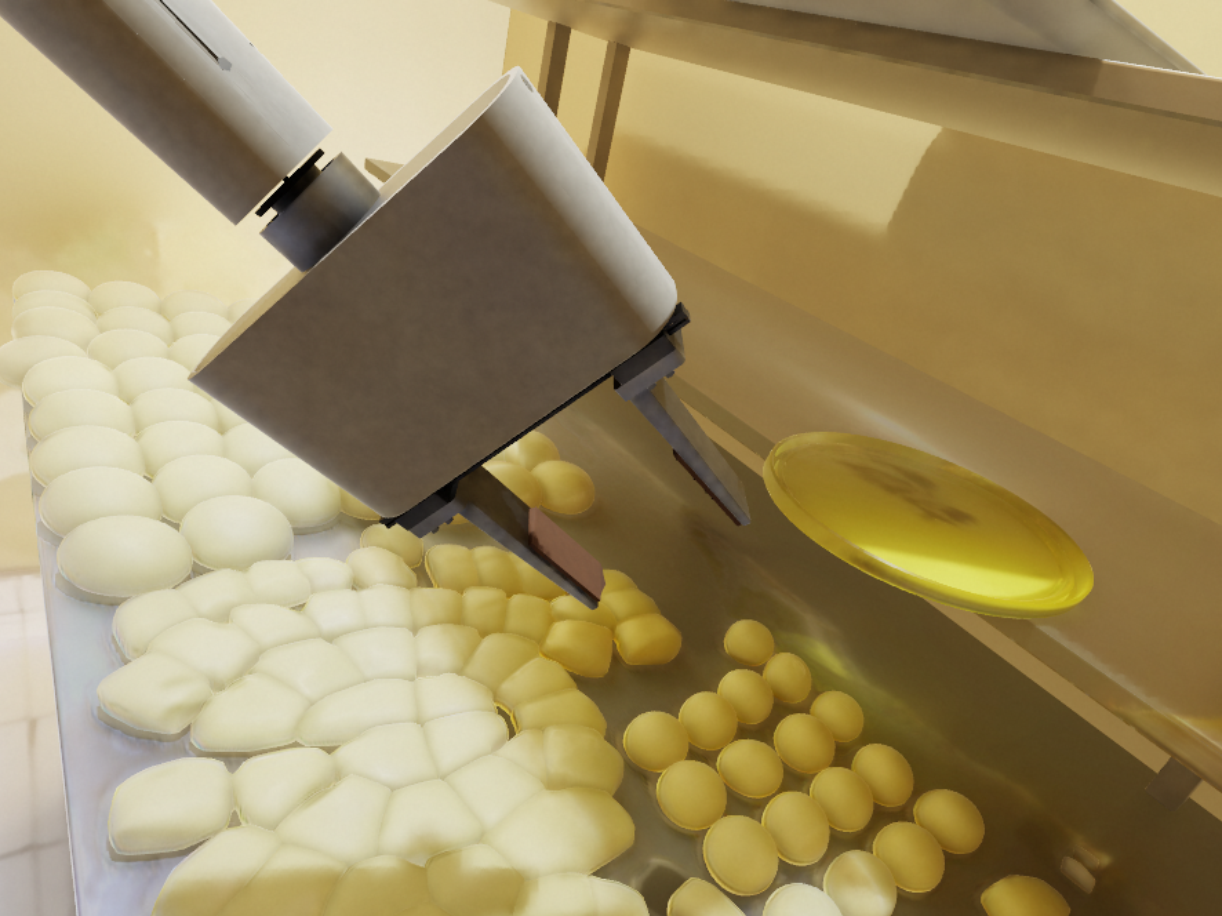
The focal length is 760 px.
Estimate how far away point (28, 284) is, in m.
0.911
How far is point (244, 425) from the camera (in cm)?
75.0
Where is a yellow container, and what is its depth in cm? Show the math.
Position in the image: (971, 524)
Edges: (767, 457), (1086, 594)
Apparent size = √((1086 − 767)² + (594 − 457)²) = 347 px
Real size ≈ 21.4 cm
Distance = focal length × real size ÷ apparent size = 760 × 21.4 ÷ 347 = 46.9 cm
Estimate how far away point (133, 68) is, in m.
0.195
